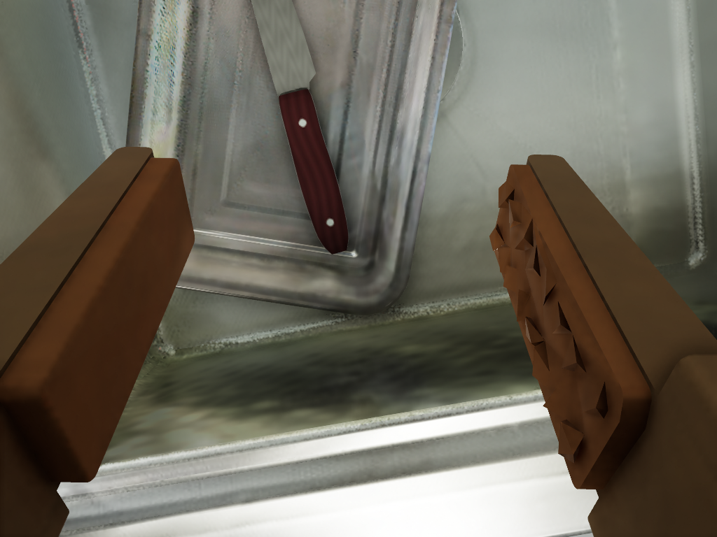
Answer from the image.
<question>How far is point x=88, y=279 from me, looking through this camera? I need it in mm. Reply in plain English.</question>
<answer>From where the picture was taken, point x=88, y=279 is about 44 millimetres away.</answer>
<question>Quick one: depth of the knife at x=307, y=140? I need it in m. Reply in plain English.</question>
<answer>Along the camera's viewing axis, the knife at x=307, y=140 is 0.372 metres out.</answer>
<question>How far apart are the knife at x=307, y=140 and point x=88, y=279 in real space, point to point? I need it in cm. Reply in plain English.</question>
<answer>distance from the knife at x=307, y=140 to point x=88, y=279 is roughly 34.1 centimetres</answer>
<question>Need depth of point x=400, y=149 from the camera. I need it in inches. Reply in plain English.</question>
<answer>Along the camera's viewing axis, point x=400, y=149 is 14.8 inches out.</answer>
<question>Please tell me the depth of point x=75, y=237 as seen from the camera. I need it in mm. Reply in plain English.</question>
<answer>Point x=75, y=237 is at a depth of 48 millimetres.</answer>
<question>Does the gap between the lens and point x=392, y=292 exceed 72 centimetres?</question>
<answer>Nope.</answer>
